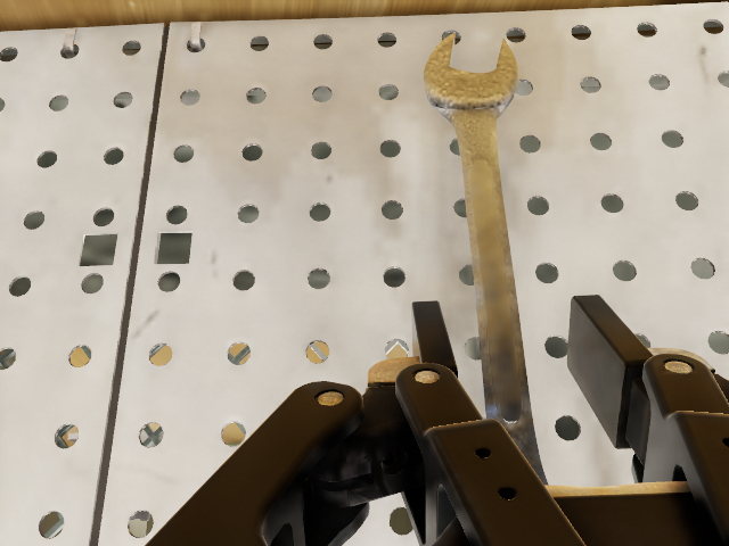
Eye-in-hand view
Estimate how far from the lens the surface at (519, 217) is. -> It's roughly 21.8 cm from the lens.
Straight-line distance, the surface at (681, 16) to the wrench seen at (510, 399)? -> That's roughly 18.5 cm.
Assess if the surface at (423, 228) is at a larger distance from the camera than the wrench seen at (510, 399). Return a boolean. -> true
The surface at (365, 282) is how far from the camera? -> It's roughly 21.1 cm from the lens.
Say the depth of the surface at (645, 292). -> I'd say 20.6 cm.
